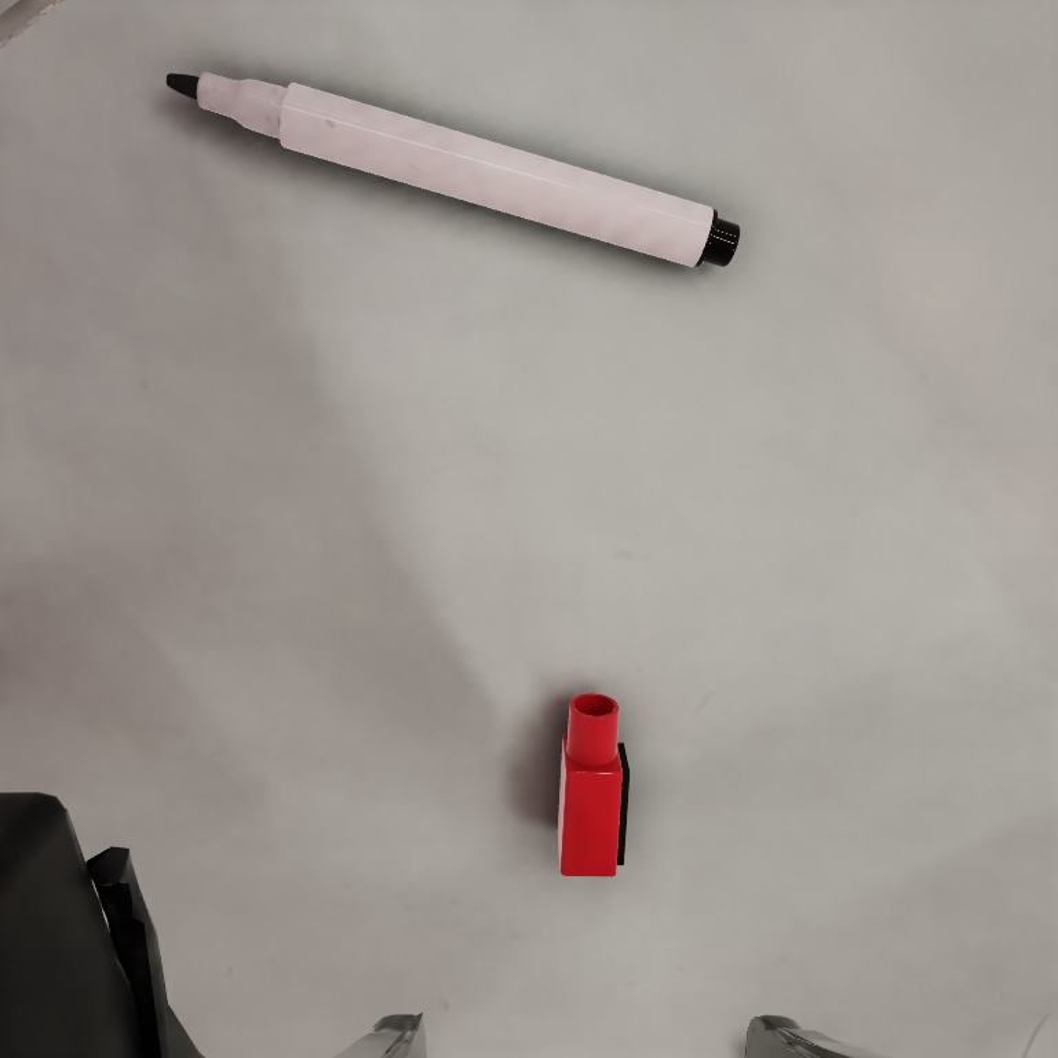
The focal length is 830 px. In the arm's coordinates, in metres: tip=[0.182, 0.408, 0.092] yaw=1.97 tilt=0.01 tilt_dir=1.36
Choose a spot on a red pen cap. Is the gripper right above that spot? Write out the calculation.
Red pen cap: pixel (586, 748)
Going straight down, the gripper lands at: (577, 830)
Offset right in the image ≈ 0.002 m
Offset up in the image ≈ 0.017 m
Image right, in the arm's axes = (cos(yaw), sin(yaw)) = (cos(1.97), sin(1.97)) = (-0.389, 0.921)
Image up, in the arm's axes = (-sin(yaw), cos(yaw)) = (-0.921, -0.389)
Move = offset right * image right + offset up * image up = 0.002 * (-0.389, 0.921) + 0.017 * (-0.921, -0.389) = (-0.016, -0.005) m
Goal = tip + move = (0.182, 0.408) + (-0.016, -0.005) = (0.166, 0.403) m
Distance to move = sqrt((-0.016)^2 + (-0.005)^2) = 0.017 m
Lined up (within 0.02 m)? 0.017 < 0.02, so yes
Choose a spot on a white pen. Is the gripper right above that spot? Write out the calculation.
White pen: pixel (535, 188)
Going straight down, the gripper lands at: (577, 830)
Offset right in the image ≈ -0.008 m
Offset up in the image ≈ 0.112 m
Image right, in the arm's axes = (cos(yaw), sin(yaw)) = (cos(1.97), sin(1.97)) = (-0.389, 0.921)
Image up, in the arm's axes = (-sin(yaw), cos(yaw)) = (-0.921, -0.389)
Move = offset right * image right + offset up * image up = -0.008 * (-0.389, 0.921) + 0.112 * (-0.921, -0.389) = (-0.100, -0.051) m
Goal = tip + move = (0.182, 0.408) + (-0.100, -0.051) = (0.082, 0.357) m
Distance to move = sqrt((-0.100)^2 + (-0.051)^2) = 0.112 m
Lined up (within 0.02 m)? 0.112 >= 0.02, so no
